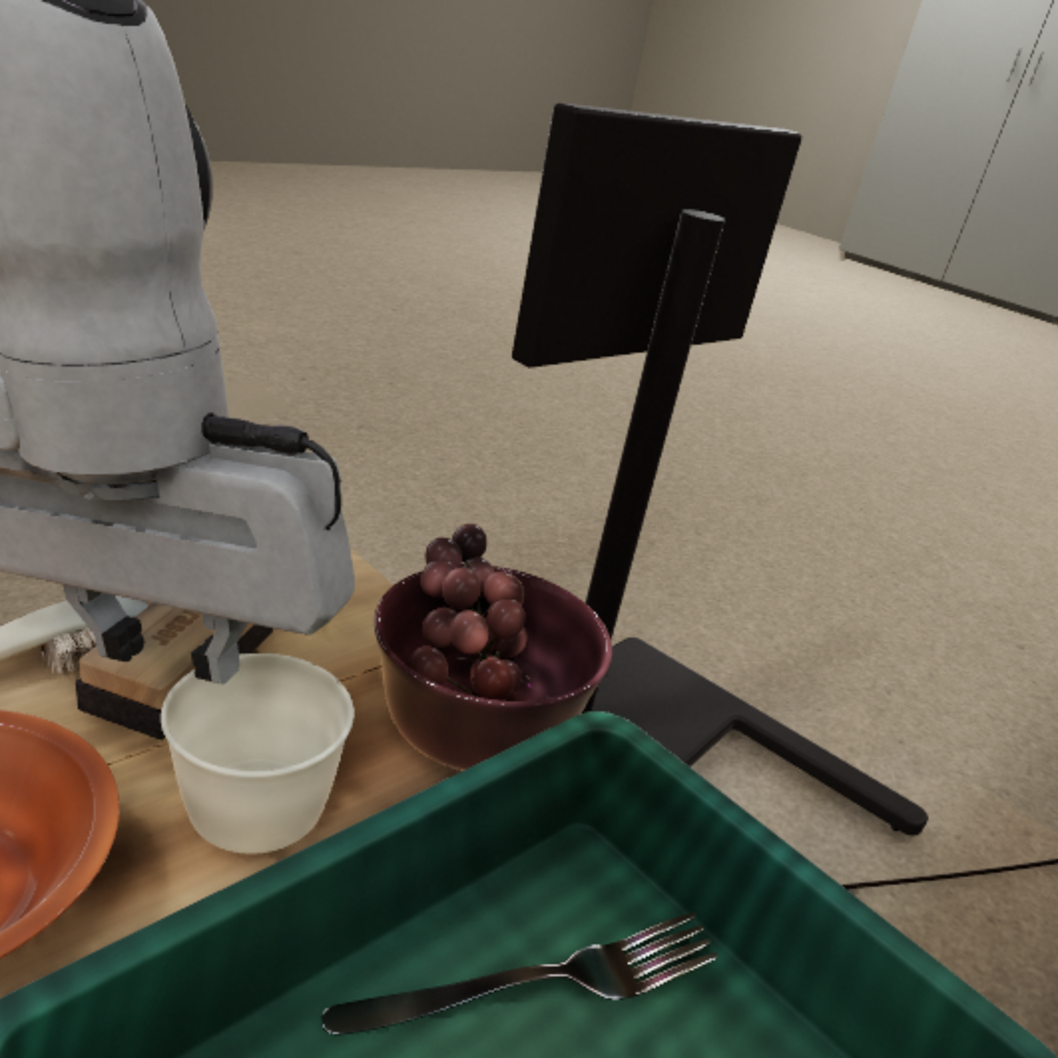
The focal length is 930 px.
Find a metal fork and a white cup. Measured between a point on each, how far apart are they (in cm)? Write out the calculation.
Metal fork: at (582, 969), depth ≈ 43.9 cm
White cup: at (230, 752), depth ≈ 51.9 cm
Difference in the image plane ≈ 21.1 cm
Depth difference = 51.9 − 43.9 = 8.0 cm
Total distance = √(difference in the image plane² + depth difference²) = √(21.1² + 8.0²) = 22.6 cm
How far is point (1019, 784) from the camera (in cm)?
137.3
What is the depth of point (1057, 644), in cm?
175.8
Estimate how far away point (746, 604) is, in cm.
168.9
